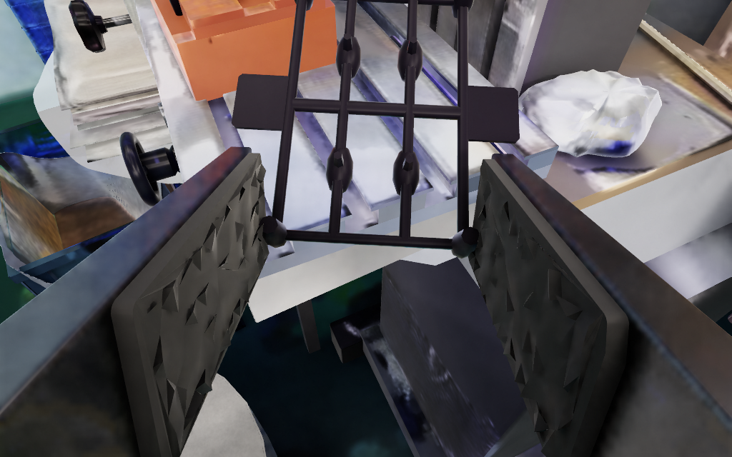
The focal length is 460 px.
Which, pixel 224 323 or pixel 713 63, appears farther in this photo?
pixel 713 63

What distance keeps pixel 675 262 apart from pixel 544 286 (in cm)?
50.6

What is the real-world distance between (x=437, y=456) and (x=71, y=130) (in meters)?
0.83

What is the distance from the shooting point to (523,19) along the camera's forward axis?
25.4 centimetres

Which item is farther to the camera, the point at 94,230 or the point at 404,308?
the point at 94,230

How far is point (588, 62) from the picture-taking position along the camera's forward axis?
1.055ft

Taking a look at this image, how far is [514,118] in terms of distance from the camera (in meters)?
0.10

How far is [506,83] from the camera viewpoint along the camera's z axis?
0.29 metres

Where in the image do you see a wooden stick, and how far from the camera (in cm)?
(727, 91), 31.7 cm

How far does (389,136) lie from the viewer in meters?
0.19

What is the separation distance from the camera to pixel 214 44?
0.20m

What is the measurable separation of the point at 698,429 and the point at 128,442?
0.05 meters

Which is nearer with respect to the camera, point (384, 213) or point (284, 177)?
point (284, 177)

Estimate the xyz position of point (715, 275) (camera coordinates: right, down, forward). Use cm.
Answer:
(34.7, 4.7, 45.6)

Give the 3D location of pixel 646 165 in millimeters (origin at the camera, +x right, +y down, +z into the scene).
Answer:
(172, -39, 282)

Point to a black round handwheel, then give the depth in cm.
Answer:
(152, 161), 26.9 cm

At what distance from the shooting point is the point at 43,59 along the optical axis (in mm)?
1409

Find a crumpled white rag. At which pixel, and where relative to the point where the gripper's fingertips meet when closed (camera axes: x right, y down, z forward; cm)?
(590, 106), offset (13.1, -6.8, 17.7)

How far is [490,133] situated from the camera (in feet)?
0.33

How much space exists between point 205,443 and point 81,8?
67.9cm
